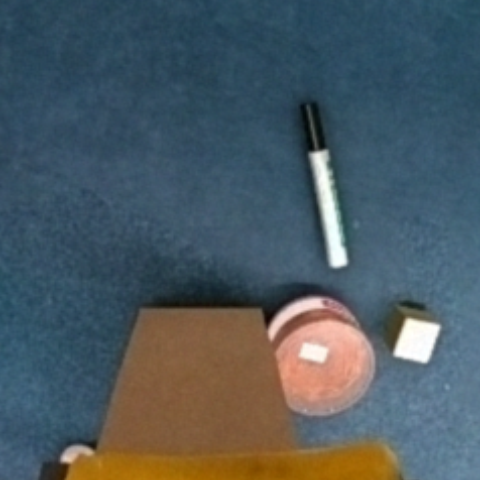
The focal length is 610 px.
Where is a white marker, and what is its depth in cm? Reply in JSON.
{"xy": [339, 257], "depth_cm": 48.9}
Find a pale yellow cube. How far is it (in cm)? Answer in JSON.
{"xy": [414, 337], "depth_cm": 48.4}
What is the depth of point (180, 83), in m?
0.484
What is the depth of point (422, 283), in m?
0.508
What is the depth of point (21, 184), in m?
0.509
